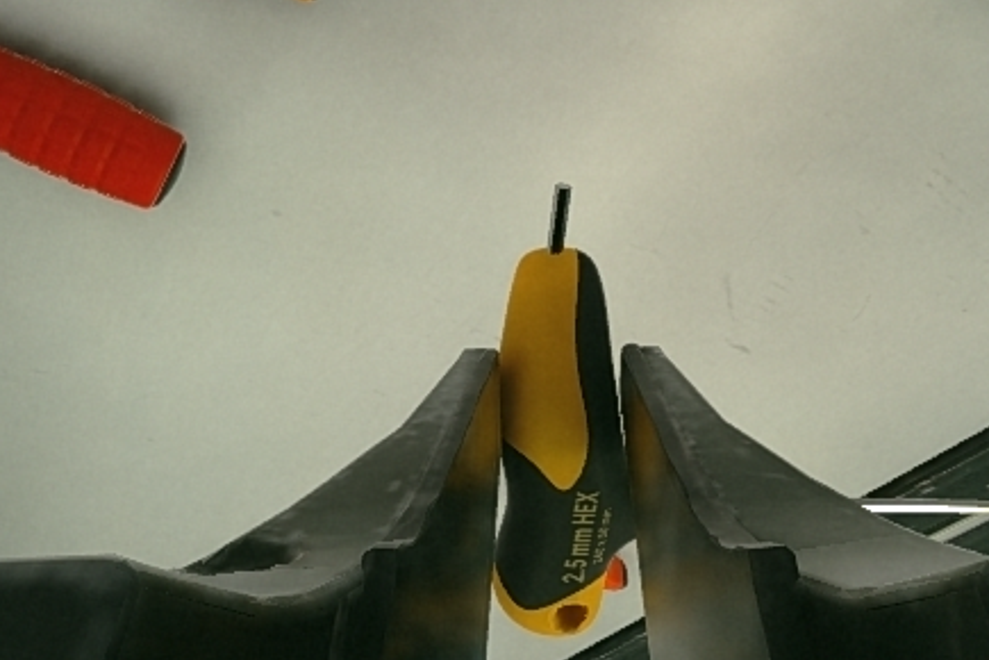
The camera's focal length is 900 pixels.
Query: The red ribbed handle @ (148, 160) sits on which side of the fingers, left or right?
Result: Left
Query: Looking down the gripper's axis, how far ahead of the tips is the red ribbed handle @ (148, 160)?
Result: 7.7 cm
